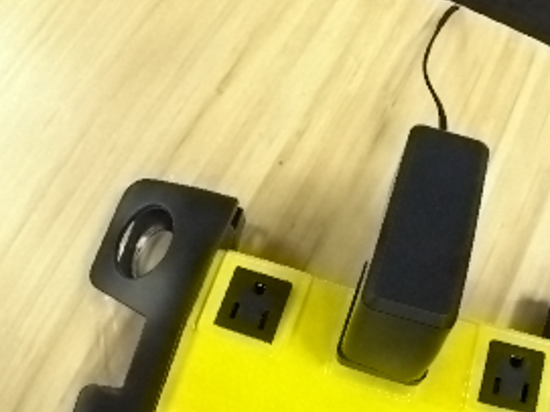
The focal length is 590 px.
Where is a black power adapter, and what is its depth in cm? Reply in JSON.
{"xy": [447, 191], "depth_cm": 19.2}
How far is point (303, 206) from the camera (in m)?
0.30
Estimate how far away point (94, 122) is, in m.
0.33
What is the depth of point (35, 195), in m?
0.31
